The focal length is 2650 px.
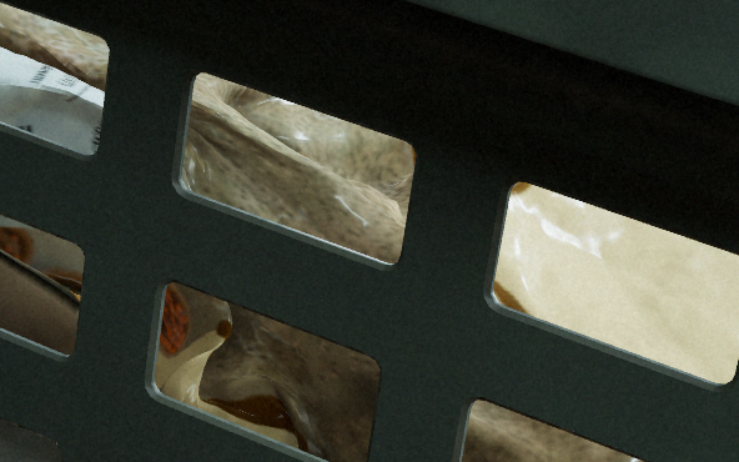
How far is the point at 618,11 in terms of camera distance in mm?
211

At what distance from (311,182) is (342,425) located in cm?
3.4

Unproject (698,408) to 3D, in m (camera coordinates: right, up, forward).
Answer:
(0.030, -0.016, 0.240)

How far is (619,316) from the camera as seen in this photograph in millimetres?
356

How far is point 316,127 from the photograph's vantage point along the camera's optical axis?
370 mm

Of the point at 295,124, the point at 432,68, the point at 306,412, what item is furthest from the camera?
the point at 295,124

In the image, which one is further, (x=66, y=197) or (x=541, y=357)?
(x=66, y=197)

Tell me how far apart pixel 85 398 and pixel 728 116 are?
81mm

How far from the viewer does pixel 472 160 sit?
24.5 centimetres

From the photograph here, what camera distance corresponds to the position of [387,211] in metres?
0.350

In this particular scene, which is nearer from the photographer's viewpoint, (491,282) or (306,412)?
(491,282)

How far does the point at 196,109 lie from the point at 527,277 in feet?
0.162

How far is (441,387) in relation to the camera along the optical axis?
0.829 feet

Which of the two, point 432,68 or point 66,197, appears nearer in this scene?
point 432,68

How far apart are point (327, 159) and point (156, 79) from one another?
0.111 meters

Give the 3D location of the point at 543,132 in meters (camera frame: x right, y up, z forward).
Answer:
(0.016, 0.009, 0.240)

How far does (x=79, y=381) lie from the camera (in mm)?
275

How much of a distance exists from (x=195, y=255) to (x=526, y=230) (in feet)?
0.346

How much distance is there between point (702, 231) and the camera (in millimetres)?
235

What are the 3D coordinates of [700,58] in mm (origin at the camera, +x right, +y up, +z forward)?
(26, 14, 208)

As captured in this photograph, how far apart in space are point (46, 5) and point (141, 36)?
0.011m

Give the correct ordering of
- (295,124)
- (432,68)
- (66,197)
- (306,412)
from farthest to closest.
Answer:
(295,124)
(306,412)
(66,197)
(432,68)

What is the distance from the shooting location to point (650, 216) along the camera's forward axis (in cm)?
23.7
